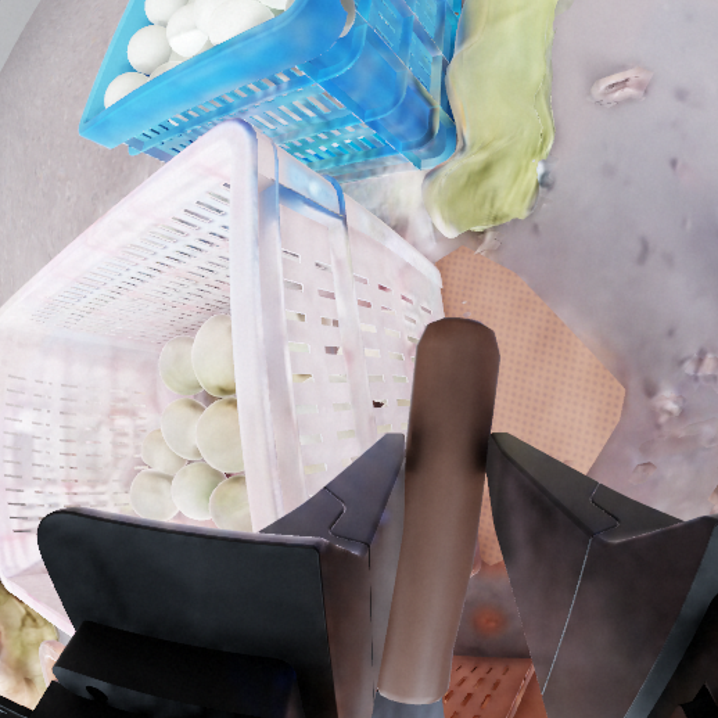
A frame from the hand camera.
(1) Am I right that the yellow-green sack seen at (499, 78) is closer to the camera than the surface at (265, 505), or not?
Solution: no
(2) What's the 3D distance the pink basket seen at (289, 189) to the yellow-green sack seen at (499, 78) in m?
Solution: 0.304 meters
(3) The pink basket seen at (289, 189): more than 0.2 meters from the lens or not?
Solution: yes
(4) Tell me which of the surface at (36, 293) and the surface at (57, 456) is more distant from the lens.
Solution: the surface at (57, 456)
